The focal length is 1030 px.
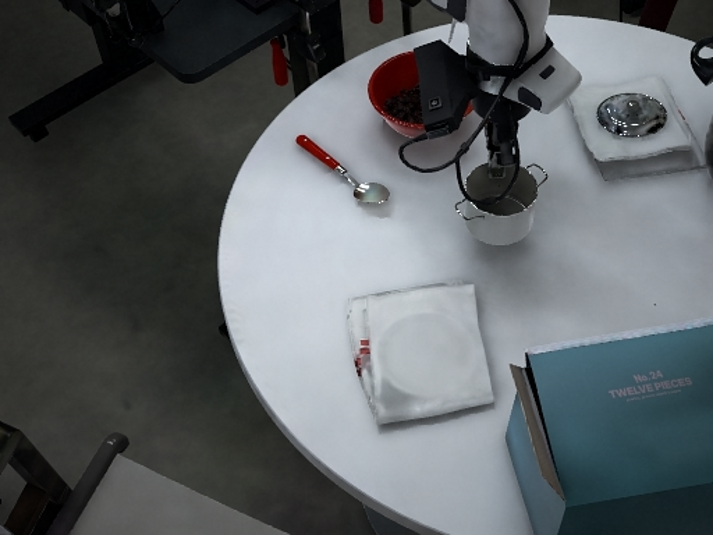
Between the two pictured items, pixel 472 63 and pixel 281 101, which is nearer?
pixel 472 63

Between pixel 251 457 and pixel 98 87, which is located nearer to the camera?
pixel 251 457

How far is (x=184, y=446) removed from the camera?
203.6cm

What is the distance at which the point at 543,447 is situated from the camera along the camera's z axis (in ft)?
3.241

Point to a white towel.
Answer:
(433, 351)

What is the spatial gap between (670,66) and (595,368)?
0.714 metres

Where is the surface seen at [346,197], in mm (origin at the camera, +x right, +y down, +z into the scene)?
(-14, -97, 1428)

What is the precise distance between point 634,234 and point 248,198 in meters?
0.525

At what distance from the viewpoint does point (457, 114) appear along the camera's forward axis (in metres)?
1.163

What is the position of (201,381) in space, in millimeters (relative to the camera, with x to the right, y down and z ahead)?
(-320, 234, 2128)

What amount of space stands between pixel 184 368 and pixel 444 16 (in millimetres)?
1271

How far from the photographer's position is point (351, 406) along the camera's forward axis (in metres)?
1.224

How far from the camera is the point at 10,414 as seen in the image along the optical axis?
6.872 feet

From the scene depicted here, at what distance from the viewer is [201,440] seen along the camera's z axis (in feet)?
6.701

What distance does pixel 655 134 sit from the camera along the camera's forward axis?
1.440 m

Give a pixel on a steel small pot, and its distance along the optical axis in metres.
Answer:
(517,215), 1.279 metres

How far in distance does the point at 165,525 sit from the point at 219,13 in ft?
2.469

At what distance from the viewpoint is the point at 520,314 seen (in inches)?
51.07

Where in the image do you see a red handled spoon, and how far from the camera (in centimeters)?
[371, 191], 142.7 centimeters

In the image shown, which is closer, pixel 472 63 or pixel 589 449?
pixel 589 449
